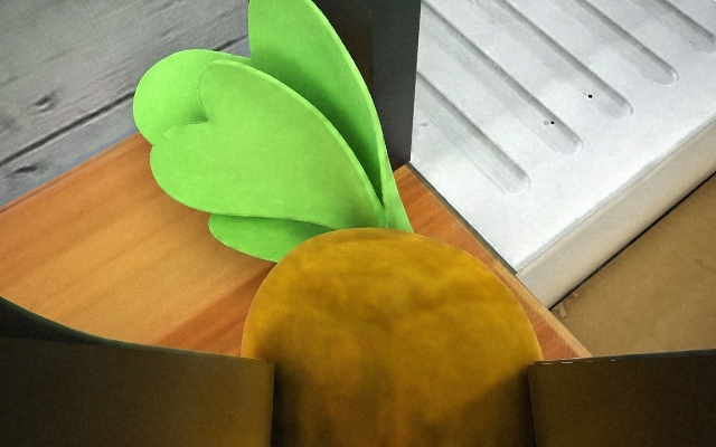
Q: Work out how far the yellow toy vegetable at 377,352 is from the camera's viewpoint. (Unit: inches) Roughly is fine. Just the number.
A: 3
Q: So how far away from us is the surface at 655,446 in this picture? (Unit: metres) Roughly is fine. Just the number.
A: 0.05
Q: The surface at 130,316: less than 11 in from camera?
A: Yep.
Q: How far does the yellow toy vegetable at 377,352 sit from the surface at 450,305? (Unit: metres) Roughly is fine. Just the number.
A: 0.01
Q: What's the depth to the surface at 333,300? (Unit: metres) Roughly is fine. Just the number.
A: 0.07
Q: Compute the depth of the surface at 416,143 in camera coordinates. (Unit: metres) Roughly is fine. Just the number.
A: 0.16
